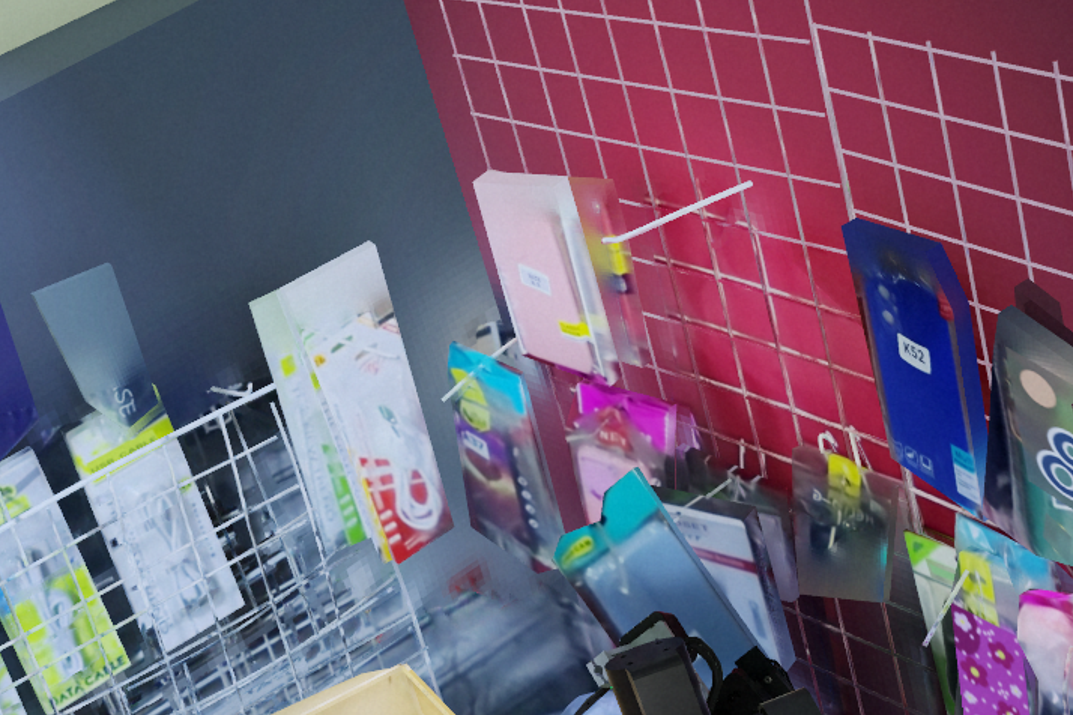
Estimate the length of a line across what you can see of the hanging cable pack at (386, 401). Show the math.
Real size ≈ 7.4 cm
Endpoints: (335, 422), (416, 389)
Size in pixels = √((416 − 335)² + (422 − 389)²) = 87 px
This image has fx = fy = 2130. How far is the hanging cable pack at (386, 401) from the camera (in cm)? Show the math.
Depth = focal length × real size / size in pixels = 2130 × 7.4 / 87 = 181.2 cm
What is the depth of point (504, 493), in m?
1.89
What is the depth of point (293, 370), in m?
1.80
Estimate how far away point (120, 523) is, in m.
1.71
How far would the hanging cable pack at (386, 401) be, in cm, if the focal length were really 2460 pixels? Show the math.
Depth = focal length × real size / size in pixels = 2460 × 7.4 / 87 = 209.2 cm
